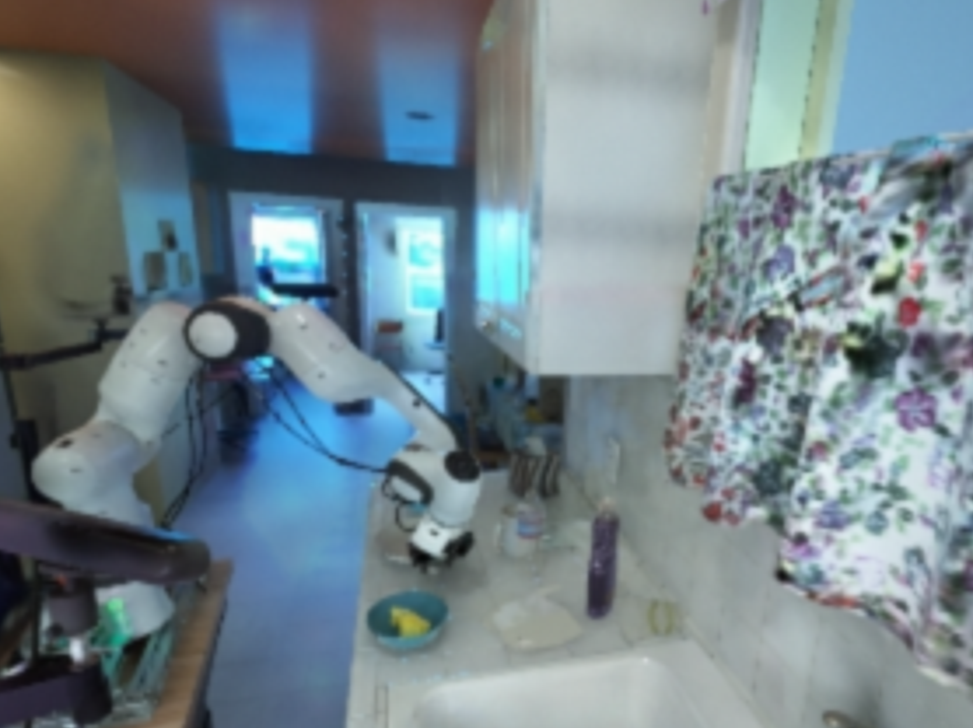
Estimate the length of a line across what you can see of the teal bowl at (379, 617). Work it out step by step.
Actual size ≈ 14.7 cm
Opposite edges: (367, 619), (448, 619)
Apparent size = 448 − 367 = 81 px
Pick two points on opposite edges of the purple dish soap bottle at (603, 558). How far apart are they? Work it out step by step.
Actual size ≈ 21.8 cm
Opposite edges: (599, 619), (607, 511)
Apparent size = √((607 − 599)² + (619 − 511)²) = 108 px
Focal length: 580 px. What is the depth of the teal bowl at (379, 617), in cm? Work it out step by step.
Depth = focal length × actual size / apparent size = 580 × 14.7 / 81 = 105.3 cm
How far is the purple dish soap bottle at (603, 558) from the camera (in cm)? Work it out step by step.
Depth = focal length × actual size / apparent size = 580 × 21.8 / 108 = 117.1 cm
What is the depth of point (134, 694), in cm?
91.9
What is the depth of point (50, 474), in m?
0.888
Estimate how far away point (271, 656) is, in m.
2.336
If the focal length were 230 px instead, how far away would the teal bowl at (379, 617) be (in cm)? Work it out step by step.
Depth = focal length × actual size / apparent size = 230 × 14.7 / 81 = 41.7 cm
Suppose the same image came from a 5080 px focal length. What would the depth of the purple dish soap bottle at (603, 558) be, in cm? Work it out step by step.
Depth = focal length × actual size / apparent size = 5080 × 21.8 / 108 = 1025.4 cm
